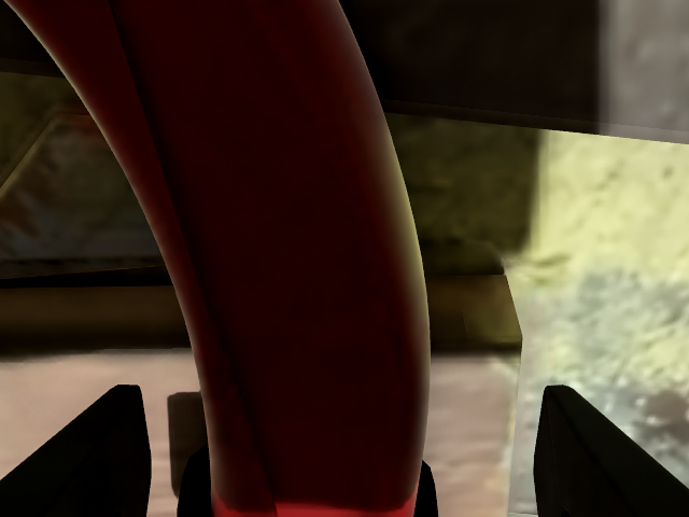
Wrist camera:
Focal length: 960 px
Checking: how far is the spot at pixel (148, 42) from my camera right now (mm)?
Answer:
The spot at pixel (148, 42) sits 82 mm from the camera.
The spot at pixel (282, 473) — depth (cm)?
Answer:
In this image, the depth of the spot at pixel (282, 473) is roughly 11.6 cm.
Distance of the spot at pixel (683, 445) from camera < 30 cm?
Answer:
Yes
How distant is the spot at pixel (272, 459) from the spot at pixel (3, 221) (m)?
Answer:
As the crow flies, the spot at pixel (3, 221) to the spot at pixel (272, 459) is 0.055 m.
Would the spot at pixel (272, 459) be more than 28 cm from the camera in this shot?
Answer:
No
